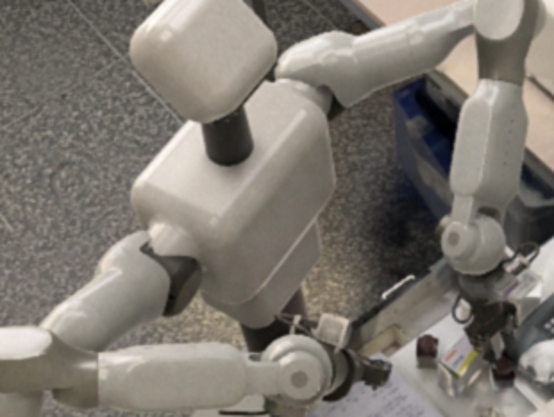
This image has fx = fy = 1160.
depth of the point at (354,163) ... 3.5 meters
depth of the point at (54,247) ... 3.4 meters
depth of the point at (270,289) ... 1.9 meters
